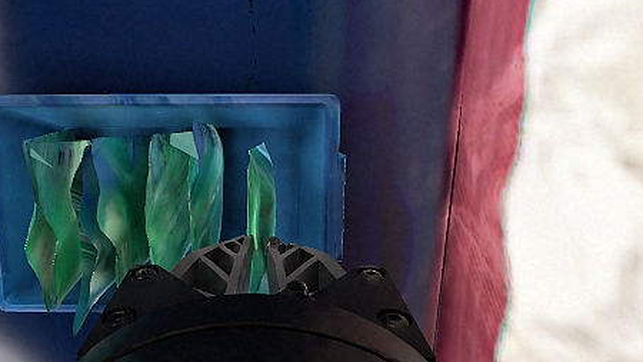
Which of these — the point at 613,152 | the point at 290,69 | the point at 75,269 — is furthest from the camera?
the point at 290,69

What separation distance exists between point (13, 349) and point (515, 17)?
304 mm

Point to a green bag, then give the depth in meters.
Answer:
(206, 211), 0.192 meters

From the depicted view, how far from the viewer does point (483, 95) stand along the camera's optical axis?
22.5 cm

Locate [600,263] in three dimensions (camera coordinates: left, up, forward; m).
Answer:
(-0.096, -0.028, 0.183)

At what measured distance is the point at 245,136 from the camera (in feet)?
0.759

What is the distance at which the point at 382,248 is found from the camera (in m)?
0.260

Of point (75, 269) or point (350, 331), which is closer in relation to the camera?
point (350, 331)

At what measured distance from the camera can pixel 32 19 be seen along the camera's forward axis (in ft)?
0.678

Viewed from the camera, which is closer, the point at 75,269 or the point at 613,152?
the point at 613,152

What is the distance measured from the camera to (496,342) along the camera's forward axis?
9.32 inches

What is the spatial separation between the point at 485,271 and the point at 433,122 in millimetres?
75

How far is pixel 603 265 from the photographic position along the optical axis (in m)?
0.182

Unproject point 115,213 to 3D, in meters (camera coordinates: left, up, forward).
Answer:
(0.084, -0.013, 0.181)

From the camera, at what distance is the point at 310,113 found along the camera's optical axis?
20.1 centimetres

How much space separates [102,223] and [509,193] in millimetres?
172

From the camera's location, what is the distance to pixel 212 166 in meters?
0.192

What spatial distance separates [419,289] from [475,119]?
0.316 feet
